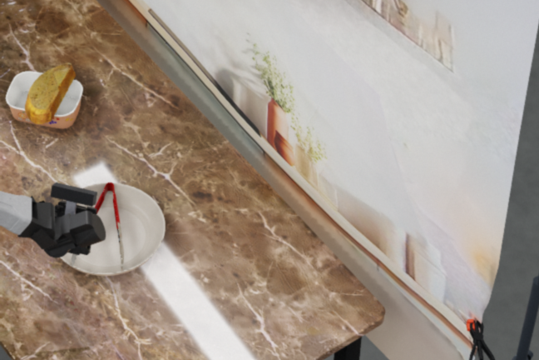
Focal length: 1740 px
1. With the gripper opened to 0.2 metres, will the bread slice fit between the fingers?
Yes.
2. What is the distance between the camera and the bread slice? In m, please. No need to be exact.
About 3.9 metres.
